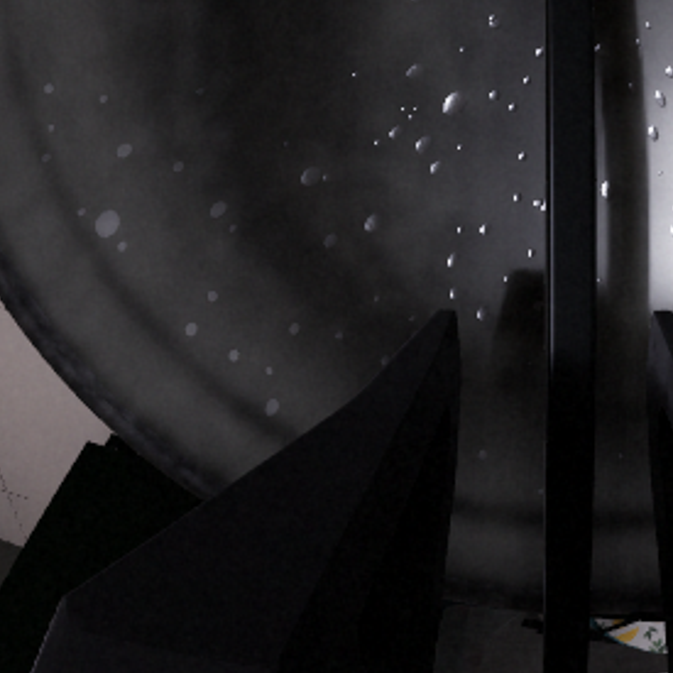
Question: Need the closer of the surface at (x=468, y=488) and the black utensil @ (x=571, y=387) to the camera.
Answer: the black utensil @ (x=571, y=387)

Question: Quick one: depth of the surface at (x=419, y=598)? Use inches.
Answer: 3.9 inches

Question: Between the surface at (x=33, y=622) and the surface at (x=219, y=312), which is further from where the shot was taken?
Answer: the surface at (x=33, y=622)

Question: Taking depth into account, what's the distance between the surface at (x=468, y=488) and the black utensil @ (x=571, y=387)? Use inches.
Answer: 1.3 inches

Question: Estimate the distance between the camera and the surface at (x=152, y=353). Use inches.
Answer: 4.7 inches

